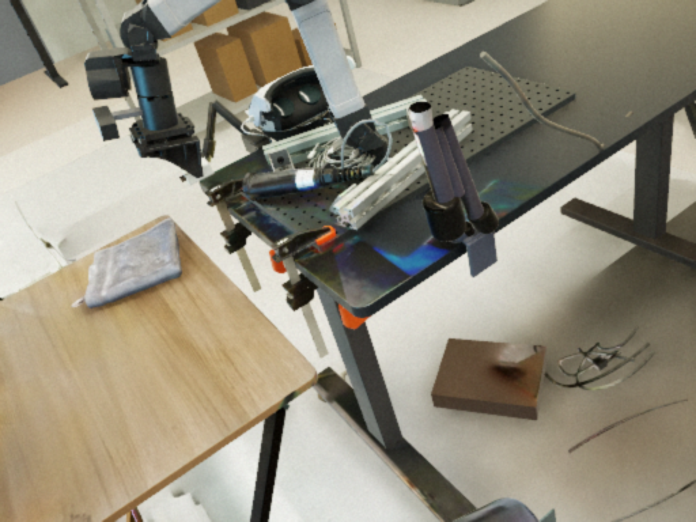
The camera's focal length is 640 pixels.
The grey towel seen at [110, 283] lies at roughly 1.13 metres from the camera.
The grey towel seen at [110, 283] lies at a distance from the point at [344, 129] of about 0.49 metres.
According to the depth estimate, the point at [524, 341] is 1.76 metres from the camera.
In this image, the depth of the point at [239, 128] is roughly 1.40 metres.
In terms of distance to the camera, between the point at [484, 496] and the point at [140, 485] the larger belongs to the point at [484, 496].
